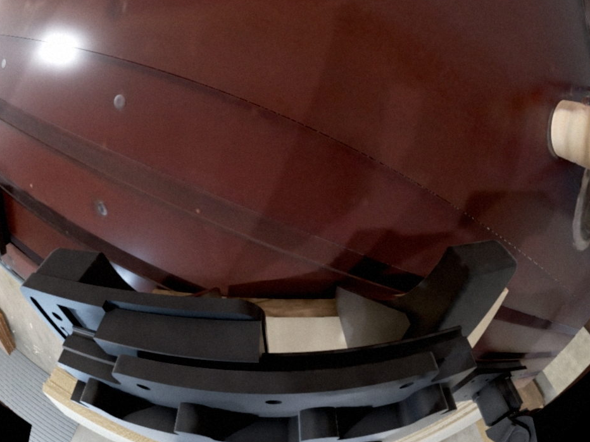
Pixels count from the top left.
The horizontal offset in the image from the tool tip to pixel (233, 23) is 2 centimeters left.
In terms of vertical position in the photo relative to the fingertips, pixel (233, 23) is further up.
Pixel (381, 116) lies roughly 12 centimeters from the fingertips.
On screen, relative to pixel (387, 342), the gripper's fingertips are higher.
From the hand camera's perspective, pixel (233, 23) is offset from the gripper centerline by 15 centimeters up.
